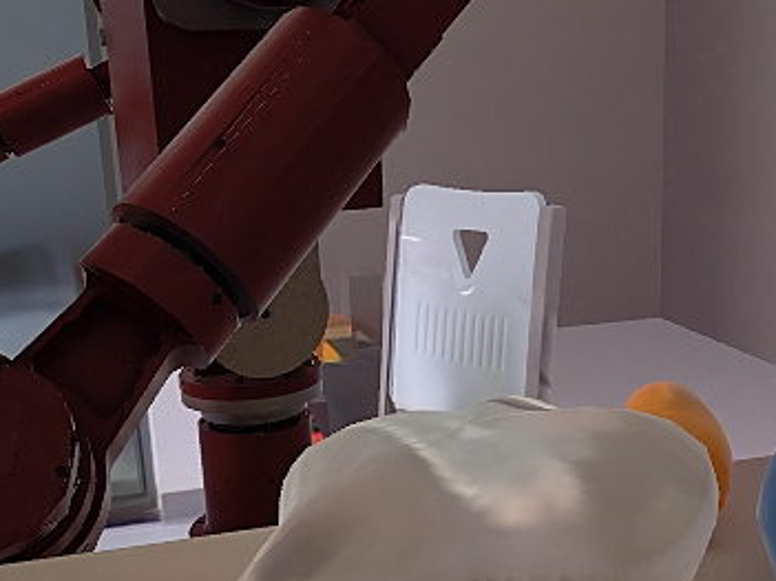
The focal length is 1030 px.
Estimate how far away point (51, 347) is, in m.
0.398
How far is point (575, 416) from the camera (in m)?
0.219
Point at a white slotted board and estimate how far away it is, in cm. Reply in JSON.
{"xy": [430, 363], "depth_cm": 180.2}
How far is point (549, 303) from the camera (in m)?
1.597
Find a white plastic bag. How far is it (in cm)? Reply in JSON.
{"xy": [388, 515], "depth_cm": 19.8}
